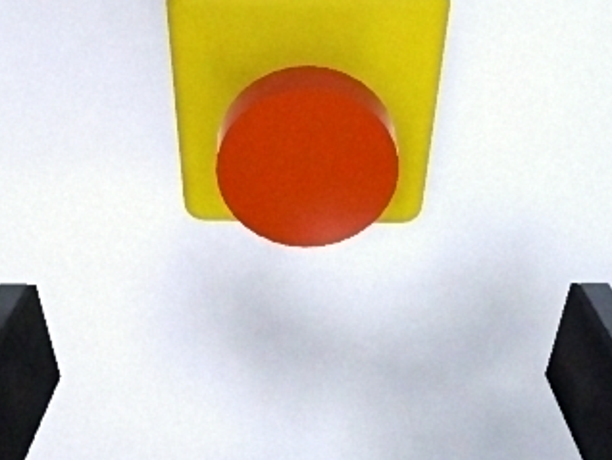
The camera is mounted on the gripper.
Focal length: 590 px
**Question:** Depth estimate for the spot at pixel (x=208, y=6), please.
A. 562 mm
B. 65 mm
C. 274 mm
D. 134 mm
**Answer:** D. 134 mm

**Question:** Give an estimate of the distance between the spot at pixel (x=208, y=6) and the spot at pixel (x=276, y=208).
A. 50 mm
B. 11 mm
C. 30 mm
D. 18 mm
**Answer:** A. 50 mm

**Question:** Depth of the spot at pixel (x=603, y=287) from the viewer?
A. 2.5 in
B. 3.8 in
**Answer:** B. 3.8 in

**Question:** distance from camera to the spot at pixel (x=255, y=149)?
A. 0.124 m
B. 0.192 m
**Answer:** A. 0.124 m

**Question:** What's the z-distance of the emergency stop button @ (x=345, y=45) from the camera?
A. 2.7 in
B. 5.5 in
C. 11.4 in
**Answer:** B. 5.5 in

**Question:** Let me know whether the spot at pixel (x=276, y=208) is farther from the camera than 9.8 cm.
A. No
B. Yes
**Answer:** B. Yes

